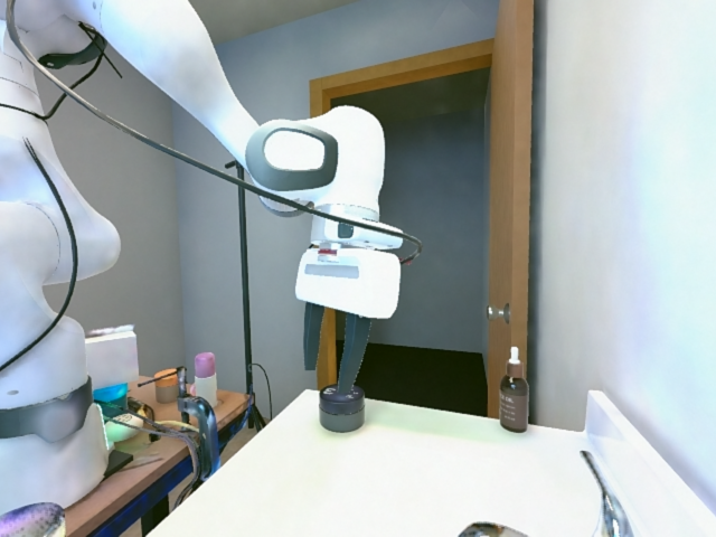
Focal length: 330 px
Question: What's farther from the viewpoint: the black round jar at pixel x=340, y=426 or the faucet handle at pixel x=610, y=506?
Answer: black round jar

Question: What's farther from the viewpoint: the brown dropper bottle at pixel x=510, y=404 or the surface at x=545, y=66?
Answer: surface at x=545, y=66

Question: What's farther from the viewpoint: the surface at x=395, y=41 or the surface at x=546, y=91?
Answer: surface at x=395, y=41

